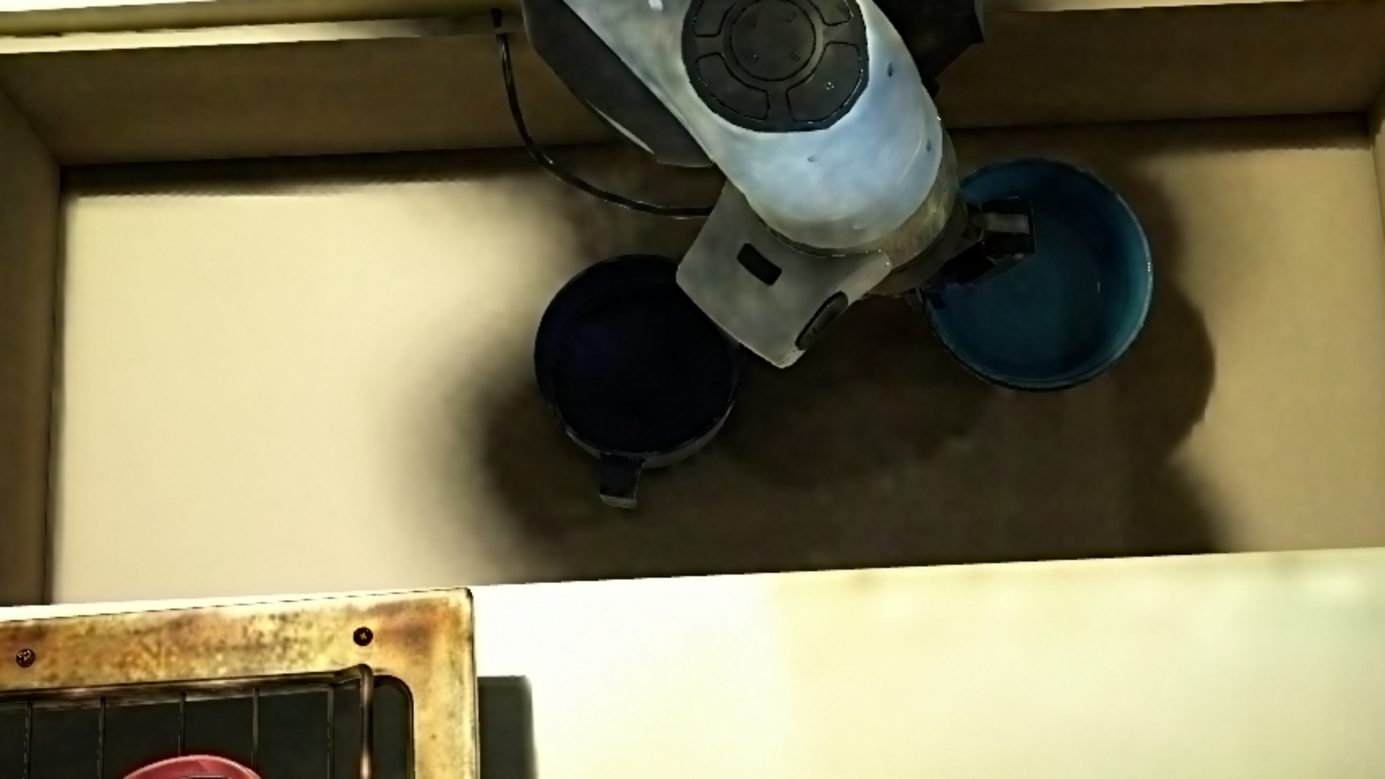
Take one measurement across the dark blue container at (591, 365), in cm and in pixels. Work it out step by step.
True size: about 11.0 cm
Edges: (566, 282), (695, 452)
Size in the image = sqrt((695 - 566)^2 + (452 - 282)^2) = 213 px
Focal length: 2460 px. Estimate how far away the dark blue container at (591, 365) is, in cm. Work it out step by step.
Distance from the camera = focal length * true size / size in the image = 2460 * 11.0 / 213 = 127.0 cm
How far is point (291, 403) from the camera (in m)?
1.298
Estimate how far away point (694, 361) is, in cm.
130.4
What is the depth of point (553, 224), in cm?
133.1
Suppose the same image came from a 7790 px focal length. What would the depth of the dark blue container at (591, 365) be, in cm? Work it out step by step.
Distance from the camera = focal length * true size / size in the image = 7790 * 11.0 / 213 = 402.3 cm
